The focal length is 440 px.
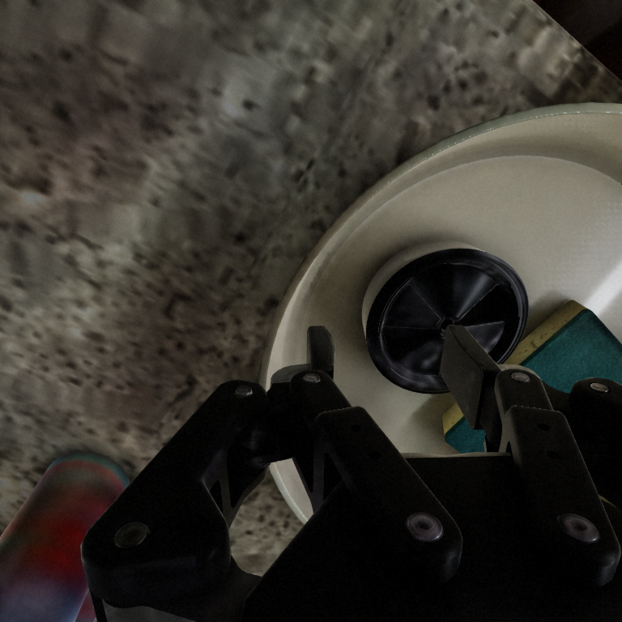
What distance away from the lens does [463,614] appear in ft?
0.207

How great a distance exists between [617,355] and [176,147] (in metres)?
0.280

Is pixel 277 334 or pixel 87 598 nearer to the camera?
pixel 277 334

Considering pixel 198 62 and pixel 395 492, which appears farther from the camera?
pixel 198 62

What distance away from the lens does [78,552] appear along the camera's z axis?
0.771ft

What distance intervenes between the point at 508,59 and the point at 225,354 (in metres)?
0.223

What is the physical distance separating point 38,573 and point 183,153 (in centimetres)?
22.2

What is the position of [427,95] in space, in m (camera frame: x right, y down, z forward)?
(0.060, -0.111, 0.225)

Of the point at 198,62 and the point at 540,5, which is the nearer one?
the point at 198,62

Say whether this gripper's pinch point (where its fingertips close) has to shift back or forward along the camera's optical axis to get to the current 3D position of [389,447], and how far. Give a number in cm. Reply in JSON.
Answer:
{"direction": "back", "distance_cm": 8.2}

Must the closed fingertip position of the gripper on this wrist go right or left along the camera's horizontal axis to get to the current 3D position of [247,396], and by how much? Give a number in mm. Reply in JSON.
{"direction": "left", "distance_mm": 44}

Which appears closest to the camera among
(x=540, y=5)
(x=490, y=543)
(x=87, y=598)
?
(x=490, y=543)

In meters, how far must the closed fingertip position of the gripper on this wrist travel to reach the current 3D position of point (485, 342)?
0.108

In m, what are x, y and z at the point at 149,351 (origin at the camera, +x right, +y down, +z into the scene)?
(-0.099, 0.025, 0.269)

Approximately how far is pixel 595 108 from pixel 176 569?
0.706 feet

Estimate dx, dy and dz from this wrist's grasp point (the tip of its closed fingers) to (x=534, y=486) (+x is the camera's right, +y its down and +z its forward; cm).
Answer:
(1.2, 1.8, -9.1)

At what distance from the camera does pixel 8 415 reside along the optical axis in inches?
11.02

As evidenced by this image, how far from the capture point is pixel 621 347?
10.27 inches

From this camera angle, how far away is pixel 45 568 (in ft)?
0.714

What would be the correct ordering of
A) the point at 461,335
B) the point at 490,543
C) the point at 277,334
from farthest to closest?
the point at 277,334 → the point at 461,335 → the point at 490,543

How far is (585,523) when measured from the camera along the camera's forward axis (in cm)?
7.0

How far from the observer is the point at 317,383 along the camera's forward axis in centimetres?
11.8

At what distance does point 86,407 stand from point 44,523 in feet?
0.226

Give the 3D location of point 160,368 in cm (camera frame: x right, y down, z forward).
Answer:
(-9.4, 3.6, 27.4)

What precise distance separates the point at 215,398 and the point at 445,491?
58mm

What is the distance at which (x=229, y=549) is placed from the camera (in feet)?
0.250

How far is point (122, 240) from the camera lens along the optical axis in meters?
0.243
